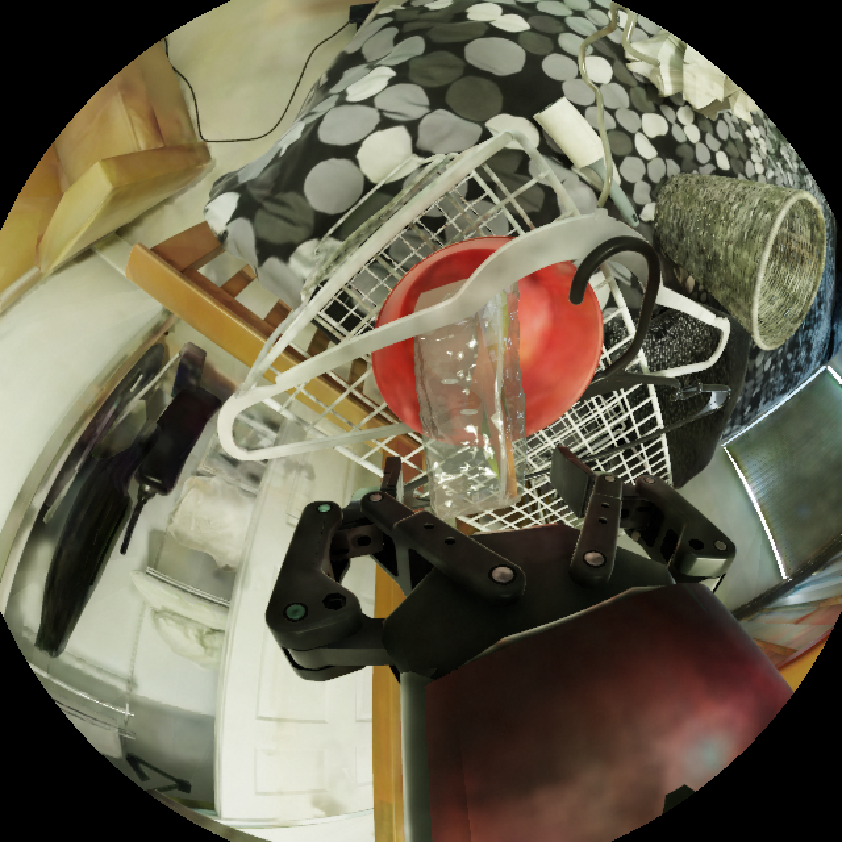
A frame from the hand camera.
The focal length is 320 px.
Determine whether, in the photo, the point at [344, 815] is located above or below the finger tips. below
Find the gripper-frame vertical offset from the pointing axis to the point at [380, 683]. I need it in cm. down 35.2
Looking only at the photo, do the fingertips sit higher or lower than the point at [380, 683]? higher
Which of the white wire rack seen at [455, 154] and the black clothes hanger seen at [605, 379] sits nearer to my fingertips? black clothes hanger
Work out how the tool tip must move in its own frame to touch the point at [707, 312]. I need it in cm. right 18.2, up 10.0, forward 1.4
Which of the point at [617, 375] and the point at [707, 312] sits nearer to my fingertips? point at [617, 375]
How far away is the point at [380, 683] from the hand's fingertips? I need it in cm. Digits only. 36.4
